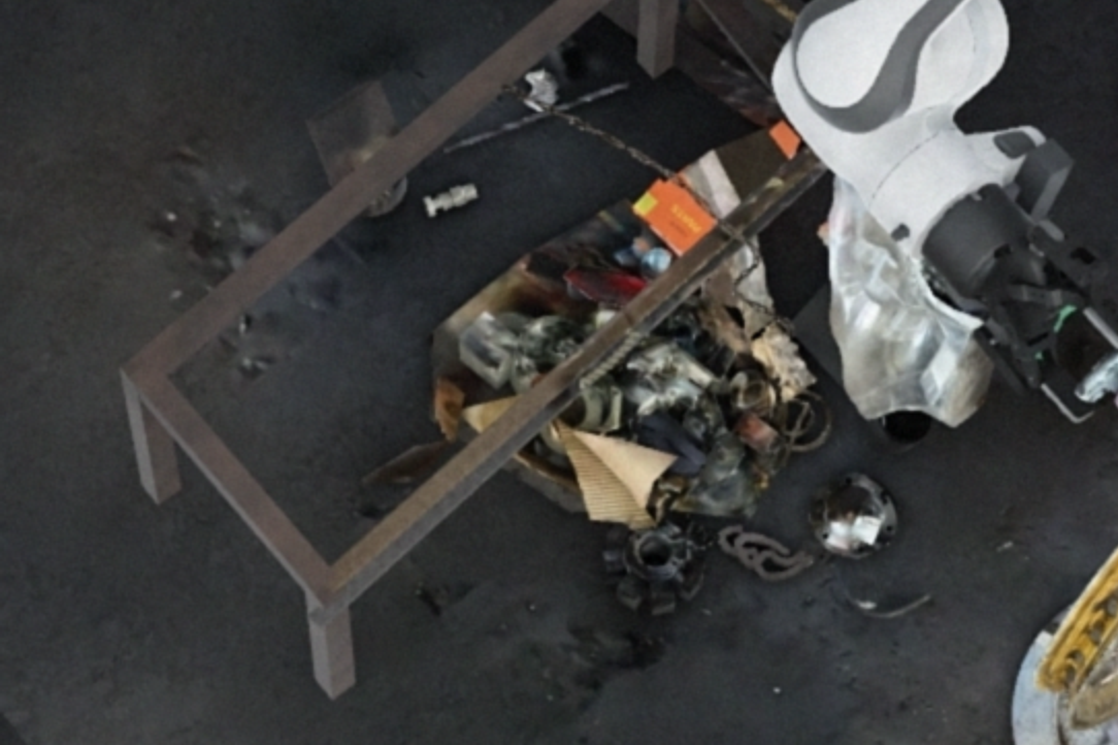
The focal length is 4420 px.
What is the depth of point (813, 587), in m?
3.440
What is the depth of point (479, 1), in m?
3.673
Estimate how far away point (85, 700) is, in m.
3.363
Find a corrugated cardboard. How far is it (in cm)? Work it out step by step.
Location: (611, 492)
Opposite edges: (586, 509), (609, 437)
Size in pixels = sqrt((609 - 586)**2 + (509 - 437)**2) = 76 px
Actual size ~ 5.9 cm
Depth = focal length * actual size / size in pixels = 4420 * 5.9 / 76 = 343.1 cm
